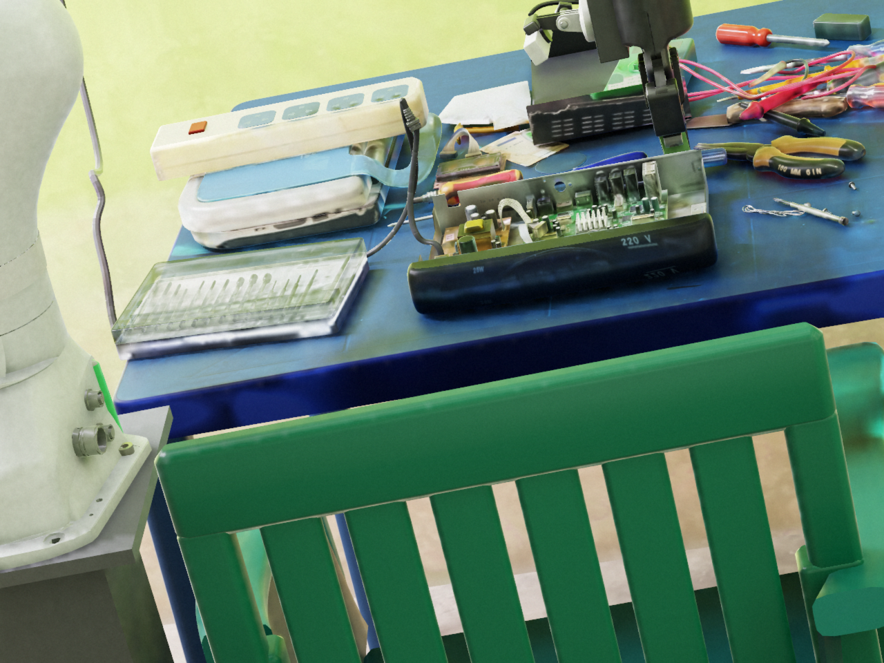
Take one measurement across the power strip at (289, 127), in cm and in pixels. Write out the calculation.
True size ≈ 27.0 cm
Opposite edges: (150, 155), (426, 101)
Size in pixels = √((426 - 150)² + (155 - 101)²) = 281 px
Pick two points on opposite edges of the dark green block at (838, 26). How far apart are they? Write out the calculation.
True size ≈ 5.7 cm
Opposite edges: (813, 26), (870, 28)
Size in pixels = √((870 - 813)² + (28 - 26)²) = 57 px
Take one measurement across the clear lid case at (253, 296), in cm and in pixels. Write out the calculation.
True size ≈ 21.3 cm
Opposite edges: (120, 313), (362, 283)
Size in pixels = √((362 - 120)² + (313 - 283)²) = 244 px
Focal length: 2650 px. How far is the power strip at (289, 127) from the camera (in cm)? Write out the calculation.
Distance from the camera = focal length · true size / size in pixels = 2650 · 27.0 / 281 = 254.6 cm
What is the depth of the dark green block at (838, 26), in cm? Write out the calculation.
Distance from the camera = focal length · true size / size in pixels = 2650 · 5.7 / 57 = 265.0 cm
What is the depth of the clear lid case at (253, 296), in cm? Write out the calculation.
Distance from the camera = focal length · true size / size in pixels = 2650 · 21.3 / 244 = 231.3 cm
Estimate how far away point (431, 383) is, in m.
2.19
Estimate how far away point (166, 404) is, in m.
2.21
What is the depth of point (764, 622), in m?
1.78
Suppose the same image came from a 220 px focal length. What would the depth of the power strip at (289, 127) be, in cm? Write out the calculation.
Distance from the camera = focal length · true size / size in pixels = 220 · 27.0 / 281 = 21.1 cm
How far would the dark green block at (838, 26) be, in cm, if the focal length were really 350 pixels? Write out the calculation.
Distance from the camera = focal length · true size / size in pixels = 350 · 5.7 / 57 = 35.0 cm
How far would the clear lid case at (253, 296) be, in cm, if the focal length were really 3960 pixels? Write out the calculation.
Distance from the camera = focal length · true size / size in pixels = 3960 · 21.3 / 244 = 345.7 cm
